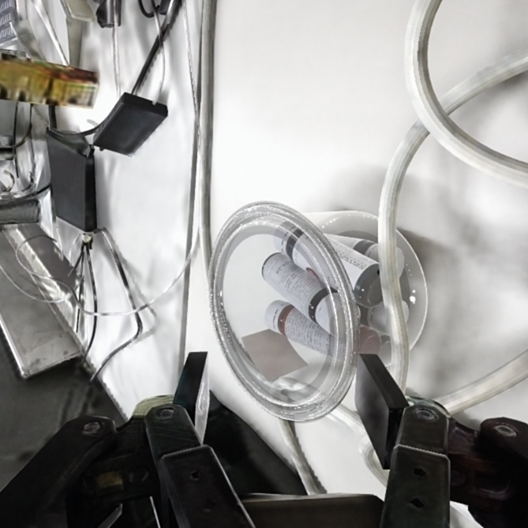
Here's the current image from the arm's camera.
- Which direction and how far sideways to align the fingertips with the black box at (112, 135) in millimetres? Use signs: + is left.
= 164
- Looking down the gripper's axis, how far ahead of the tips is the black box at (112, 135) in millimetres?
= 364
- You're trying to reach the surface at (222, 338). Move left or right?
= left
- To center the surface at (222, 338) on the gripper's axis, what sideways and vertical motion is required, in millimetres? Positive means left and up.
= (30, -40)
